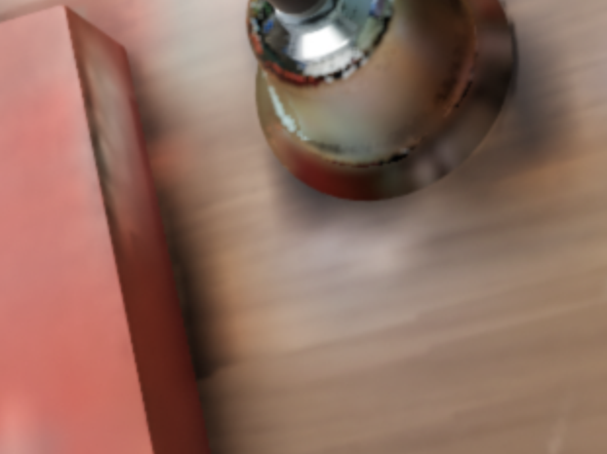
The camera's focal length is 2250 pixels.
Q1. How far into the scene is the hand bell near (418, 67), counting from the camera?
Options: 495 millimeters | 336 millimeters
A1. 495 millimeters

Q2. How far into the scene is the surface at (498, 330), counting from the camera?
Options: 500 millimeters | 989 millimeters
A2. 500 millimeters

Q3. How far into the scene is the surface at (483, 112), counting from the camera?
Options: 350 millimeters | 1080 millimeters | 510 millimeters | 742 millimeters
A3. 510 millimeters

Q4. How far into the scene is the surface at (358, 301), counting from the camera?
Options: 332 millimeters | 515 millimeters | 214 millimeters | 800 millimeters
A4. 515 millimeters

